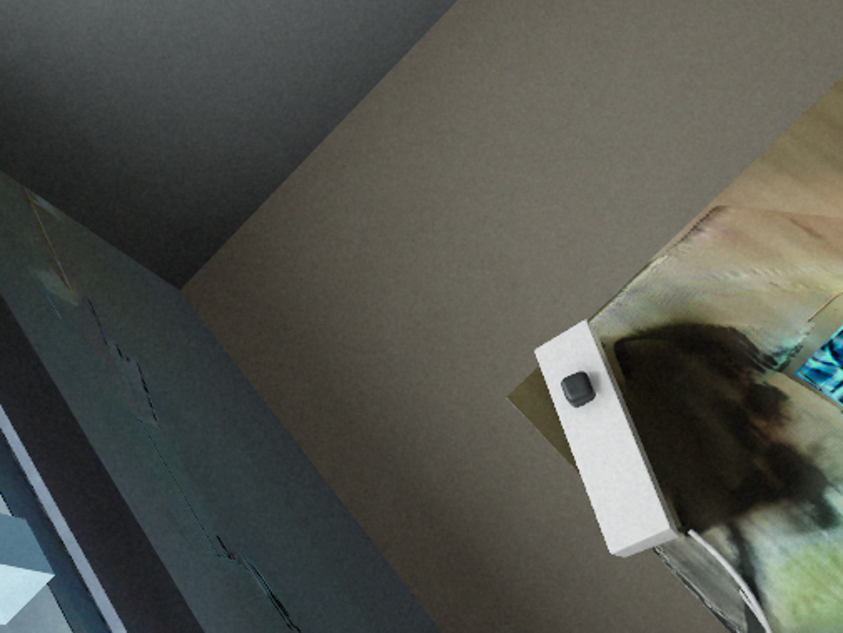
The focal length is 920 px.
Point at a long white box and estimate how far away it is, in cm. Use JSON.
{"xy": [588, 396], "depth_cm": 76.9}
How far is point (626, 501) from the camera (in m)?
0.746
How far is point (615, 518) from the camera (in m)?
0.750
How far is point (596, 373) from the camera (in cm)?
78.1
